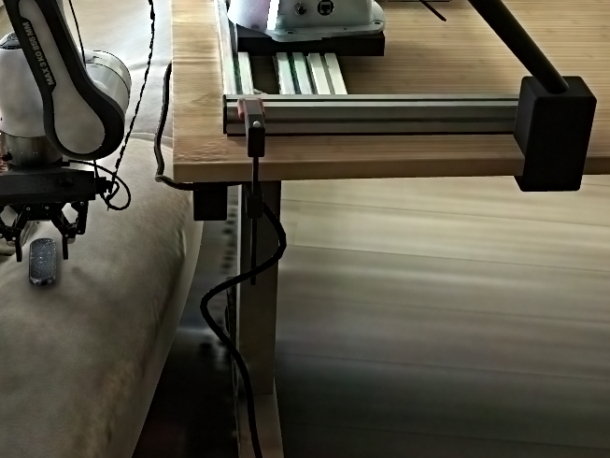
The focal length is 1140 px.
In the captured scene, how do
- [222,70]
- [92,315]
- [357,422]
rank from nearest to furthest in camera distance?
[222,70], [92,315], [357,422]

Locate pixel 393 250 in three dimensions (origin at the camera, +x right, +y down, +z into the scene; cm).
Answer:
(19.7, 4.9, 252.1)

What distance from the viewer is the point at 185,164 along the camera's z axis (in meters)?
1.372

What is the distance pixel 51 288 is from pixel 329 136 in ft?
1.612

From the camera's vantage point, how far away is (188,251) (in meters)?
1.915

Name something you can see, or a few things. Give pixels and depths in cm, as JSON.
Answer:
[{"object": "hanging cord", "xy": [254, 436], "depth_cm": 152.5}, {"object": "dark remote", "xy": [40, 259], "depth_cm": 169.2}]

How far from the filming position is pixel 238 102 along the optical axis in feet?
4.618

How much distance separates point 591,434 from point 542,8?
0.769 m

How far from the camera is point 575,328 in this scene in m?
2.310

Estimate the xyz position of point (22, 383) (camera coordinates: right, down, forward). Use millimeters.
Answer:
(-365, 200, 1490)

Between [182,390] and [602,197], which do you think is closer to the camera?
[182,390]

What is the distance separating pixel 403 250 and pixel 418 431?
578mm

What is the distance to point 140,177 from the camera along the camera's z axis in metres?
1.937

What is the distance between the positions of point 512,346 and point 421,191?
60.4cm

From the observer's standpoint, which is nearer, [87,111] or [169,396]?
[87,111]

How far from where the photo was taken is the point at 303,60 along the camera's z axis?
60.70 inches

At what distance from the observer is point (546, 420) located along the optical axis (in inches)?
81.69

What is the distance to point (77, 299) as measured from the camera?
1.640 m
